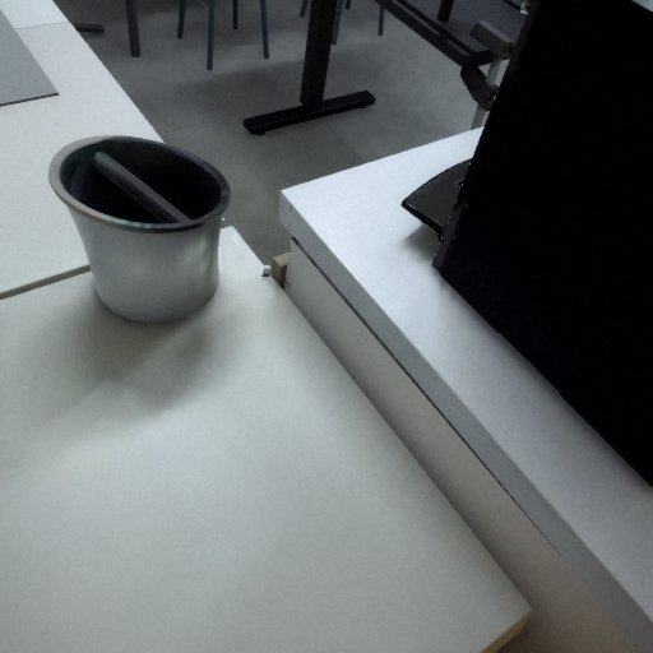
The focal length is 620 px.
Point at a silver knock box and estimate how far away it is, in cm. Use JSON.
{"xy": [143, 185], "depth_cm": 67.6}
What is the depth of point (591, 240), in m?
0.498
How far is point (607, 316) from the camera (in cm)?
51.2
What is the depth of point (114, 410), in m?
0.665
